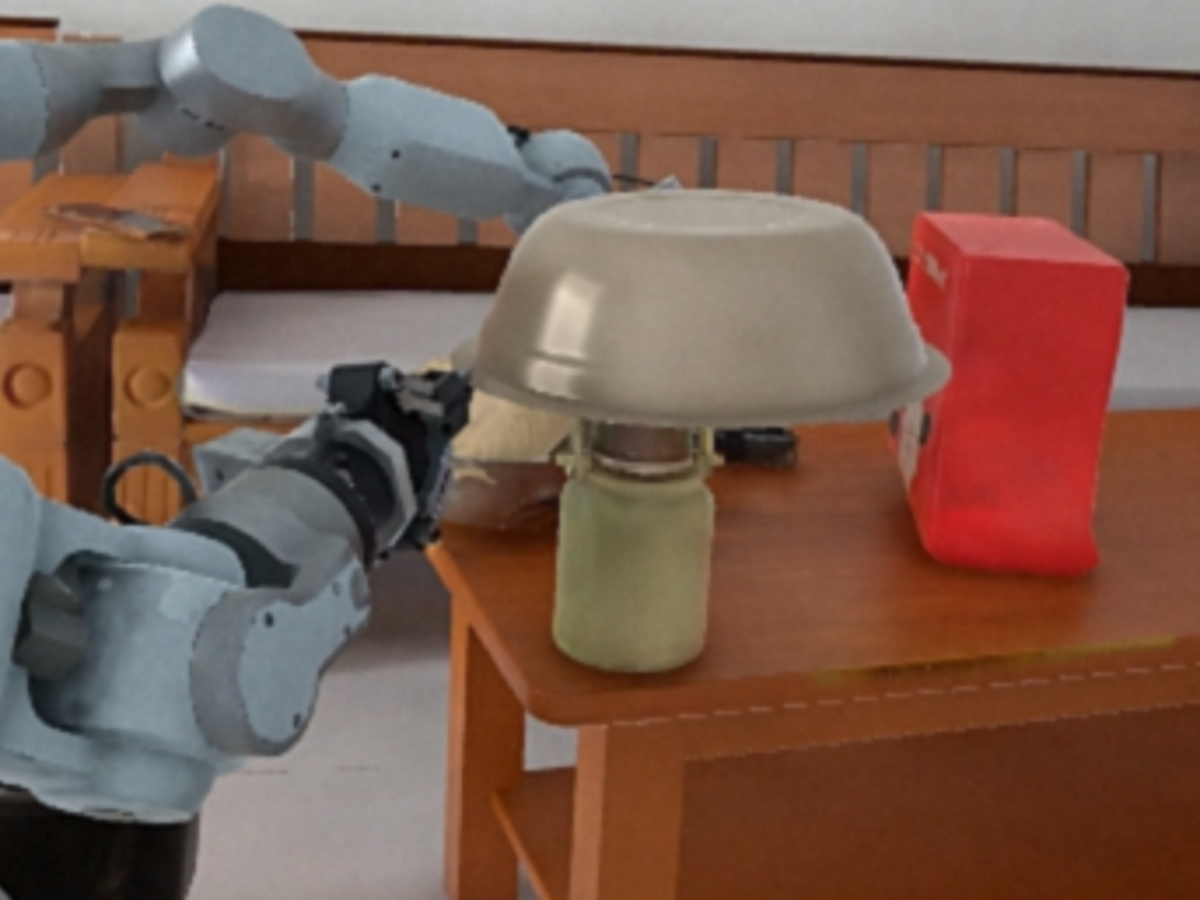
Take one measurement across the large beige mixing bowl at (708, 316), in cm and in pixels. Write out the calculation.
Actual size ≈ 21.4 cm
Edges: (490, 308), (909, 308)
Apparent size = 909 − 490 = 419 px
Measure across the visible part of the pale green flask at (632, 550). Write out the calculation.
Actual size ≈ 13.5 cm
Edges: (623, 671), (639, 472)
Apparent size = √((639 − 623)² + (671 − 472)²) = 200 px
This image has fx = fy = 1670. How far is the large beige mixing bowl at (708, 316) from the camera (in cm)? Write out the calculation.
Distance = focal length × actual size / apparent size = 1670 × 21.4 / 419 = 85.3 cm
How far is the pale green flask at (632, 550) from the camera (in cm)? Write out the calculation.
Distance = focal length × actual size / apparent size = 1670 × 13.5 / 200 = 112.7 cm
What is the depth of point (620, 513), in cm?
108.9
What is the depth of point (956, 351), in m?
1.317
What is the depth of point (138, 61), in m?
1.286
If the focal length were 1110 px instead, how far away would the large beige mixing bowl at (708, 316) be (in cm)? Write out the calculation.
Distance = focal length × actual size / apparent size = 1110 × 21.4 / 419 = 56.7 cm
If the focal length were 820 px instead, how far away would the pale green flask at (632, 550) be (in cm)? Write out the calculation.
Distance = focal length × actual size / apparent size = 820 × 13.5 / 200 = 55.4 cm
